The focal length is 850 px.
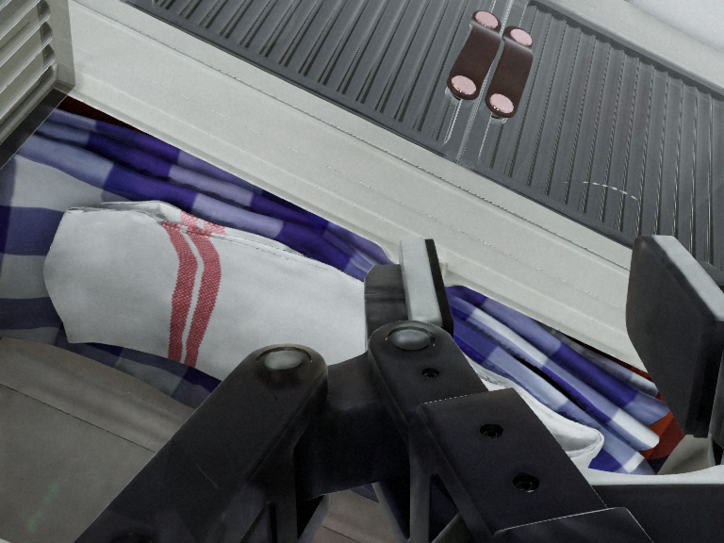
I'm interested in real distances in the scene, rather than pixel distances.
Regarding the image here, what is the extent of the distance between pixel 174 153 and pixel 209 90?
0.036m

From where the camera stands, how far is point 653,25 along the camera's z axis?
0.618 meters

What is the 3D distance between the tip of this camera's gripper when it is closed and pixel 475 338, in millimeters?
265

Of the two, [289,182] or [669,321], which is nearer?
[669,321]

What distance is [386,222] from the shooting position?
16.19 inches

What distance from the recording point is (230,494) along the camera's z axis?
9.2 cm

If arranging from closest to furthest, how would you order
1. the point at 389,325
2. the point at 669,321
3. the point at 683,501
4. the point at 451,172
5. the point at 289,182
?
the point at 683,501 → the point at 389,325 → the point at 669,321 → the point at 289,182 → the point at 451,172

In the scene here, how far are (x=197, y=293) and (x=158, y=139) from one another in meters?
0.112

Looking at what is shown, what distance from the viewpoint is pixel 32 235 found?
1.533ft

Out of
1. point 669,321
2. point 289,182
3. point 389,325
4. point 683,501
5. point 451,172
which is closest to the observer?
point 683,501

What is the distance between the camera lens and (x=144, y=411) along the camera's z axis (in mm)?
623

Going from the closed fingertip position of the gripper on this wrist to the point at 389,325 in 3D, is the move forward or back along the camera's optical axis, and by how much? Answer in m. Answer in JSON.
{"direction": "back", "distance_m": 0.044}

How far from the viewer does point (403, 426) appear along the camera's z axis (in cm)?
10.6

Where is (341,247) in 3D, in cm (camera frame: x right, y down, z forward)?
(-1.0, -1.2, 44.0)

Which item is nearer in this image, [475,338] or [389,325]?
[389,325]

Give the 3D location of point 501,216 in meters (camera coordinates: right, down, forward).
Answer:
(0.072, -0.029, 0.441)

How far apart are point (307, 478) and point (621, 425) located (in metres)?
0.345

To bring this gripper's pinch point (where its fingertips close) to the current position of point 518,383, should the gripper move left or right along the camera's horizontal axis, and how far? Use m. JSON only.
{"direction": "right", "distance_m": 0.048}

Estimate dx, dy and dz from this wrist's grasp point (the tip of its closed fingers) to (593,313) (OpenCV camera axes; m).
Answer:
(0.082, 0.018, 0.253)

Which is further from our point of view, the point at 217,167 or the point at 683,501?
the point at 217,167

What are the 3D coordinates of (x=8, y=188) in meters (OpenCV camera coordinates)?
(-0.181, -0.043, 0.436)

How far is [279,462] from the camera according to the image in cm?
10.3

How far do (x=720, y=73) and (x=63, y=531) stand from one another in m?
0.552

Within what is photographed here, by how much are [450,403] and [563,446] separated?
0.370 metres

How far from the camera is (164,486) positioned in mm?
93

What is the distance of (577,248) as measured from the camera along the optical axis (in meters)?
0.447

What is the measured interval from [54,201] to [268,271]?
11.8cm
